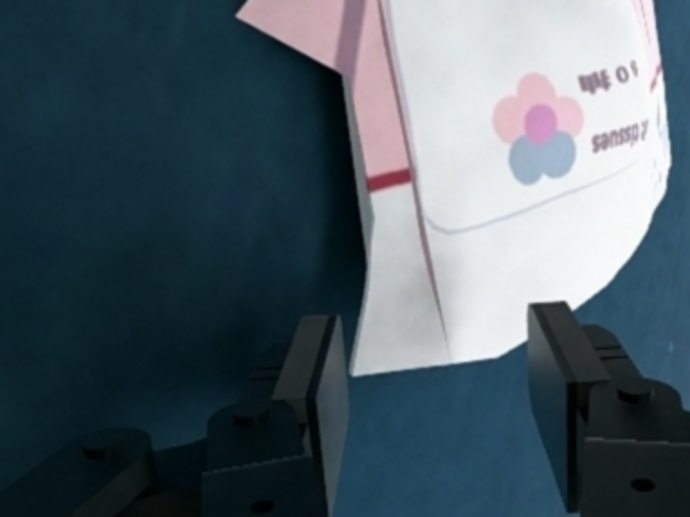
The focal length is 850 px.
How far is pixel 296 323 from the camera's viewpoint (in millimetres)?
170

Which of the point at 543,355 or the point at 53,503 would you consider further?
the point at 543,355

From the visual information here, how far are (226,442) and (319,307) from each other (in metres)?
0.067

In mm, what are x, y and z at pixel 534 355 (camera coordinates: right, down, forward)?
(34, 18, 150)

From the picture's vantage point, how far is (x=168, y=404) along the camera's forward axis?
0.484 feet

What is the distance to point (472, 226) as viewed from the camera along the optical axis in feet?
0.588

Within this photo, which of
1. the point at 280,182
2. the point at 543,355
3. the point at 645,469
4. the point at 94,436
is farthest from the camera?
the point at 280,182

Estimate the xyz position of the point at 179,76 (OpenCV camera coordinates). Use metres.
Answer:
(-0.027, -0.030, 0.142)

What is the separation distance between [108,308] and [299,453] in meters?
0.046

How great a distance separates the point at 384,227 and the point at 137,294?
50 millimetres

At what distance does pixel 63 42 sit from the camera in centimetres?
12.5

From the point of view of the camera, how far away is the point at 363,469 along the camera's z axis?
0.635 ft

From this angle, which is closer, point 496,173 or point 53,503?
point 53,503

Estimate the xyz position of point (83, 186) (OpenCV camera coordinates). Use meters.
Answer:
(-0.039, -0.011, 0.130)

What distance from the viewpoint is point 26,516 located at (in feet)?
0.325

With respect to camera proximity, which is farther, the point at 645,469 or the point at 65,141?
the point at 65,141

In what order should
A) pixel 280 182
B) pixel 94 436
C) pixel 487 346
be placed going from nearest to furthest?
pixel 94 436 < pixel 280 182 < pixel 487 346

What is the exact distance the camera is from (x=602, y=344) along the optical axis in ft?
0.461

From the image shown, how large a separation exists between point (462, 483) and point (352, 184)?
0.322 feet

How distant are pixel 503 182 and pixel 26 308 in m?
0.101

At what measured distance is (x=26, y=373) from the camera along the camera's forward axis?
12.7 cm

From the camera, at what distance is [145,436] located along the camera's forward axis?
4.51 inches
